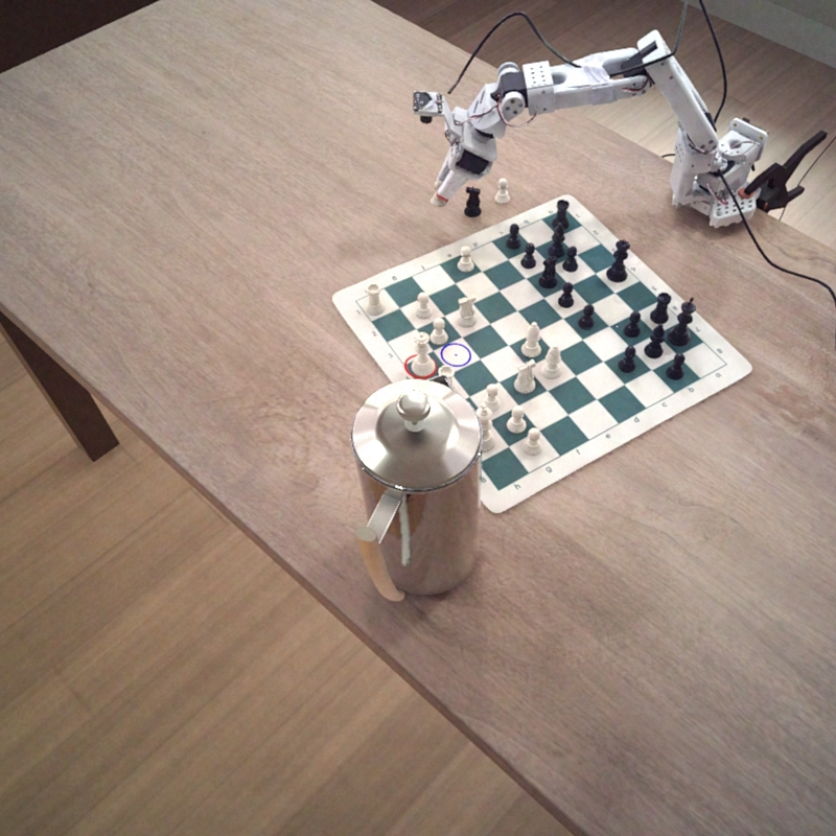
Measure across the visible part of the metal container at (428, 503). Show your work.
Actual span: about 9.6 cm
Opposite edges: (364, 507), (480, 500)
Span in the image = sqrt((480 - 364)^2 + (507 - 500)^2) = 116 px
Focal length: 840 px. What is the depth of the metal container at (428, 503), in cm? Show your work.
Depth = focal length * actual span / span in the image = 840 * 9.6 / 116 = 69.5 cm
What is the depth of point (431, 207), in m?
1.093
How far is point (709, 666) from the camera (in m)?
0.744
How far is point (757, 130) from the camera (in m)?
1.029
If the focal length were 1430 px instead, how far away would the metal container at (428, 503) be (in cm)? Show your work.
Depth = focal length * actual span / span in the image = 1430 * 9.6 / 116 = 118.3 cm
